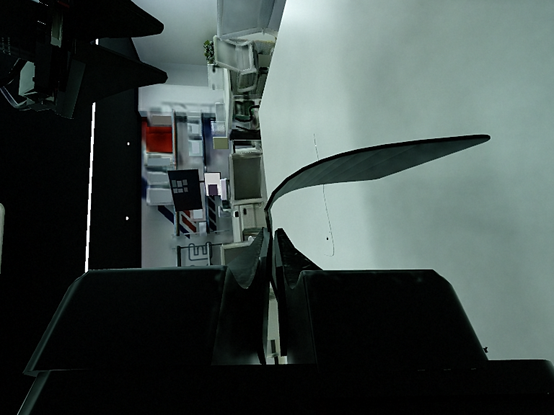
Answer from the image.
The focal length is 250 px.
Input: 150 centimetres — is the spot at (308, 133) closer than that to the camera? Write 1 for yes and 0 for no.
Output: 1
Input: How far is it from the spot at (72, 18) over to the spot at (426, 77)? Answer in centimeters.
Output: 38.8 centimetres
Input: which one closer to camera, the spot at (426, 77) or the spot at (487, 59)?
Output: the spot at (487, 59)
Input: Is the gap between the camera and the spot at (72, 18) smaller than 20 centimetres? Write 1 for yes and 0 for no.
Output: 0
